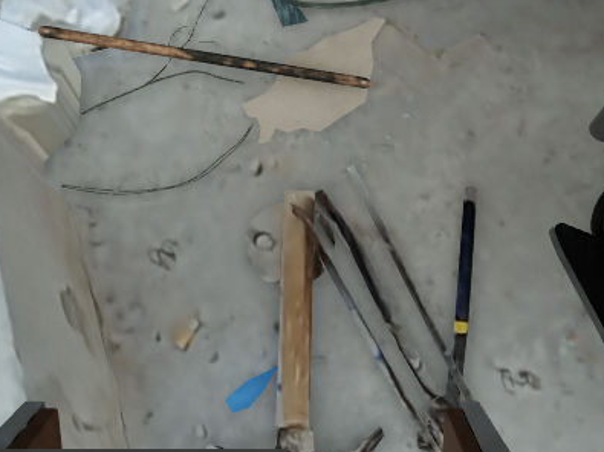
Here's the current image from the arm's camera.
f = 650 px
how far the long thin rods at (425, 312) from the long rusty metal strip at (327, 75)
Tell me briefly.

24.9 cm or so.

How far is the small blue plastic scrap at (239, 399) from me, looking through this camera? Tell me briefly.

Roughly 52.9 cm from the viewpoint.

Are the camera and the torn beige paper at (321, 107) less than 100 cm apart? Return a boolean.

true

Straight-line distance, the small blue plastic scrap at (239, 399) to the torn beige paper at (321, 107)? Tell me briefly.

About 28.1 cm, straight-line.

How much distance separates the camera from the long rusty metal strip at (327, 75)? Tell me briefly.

Estimated at 62.8 cm.

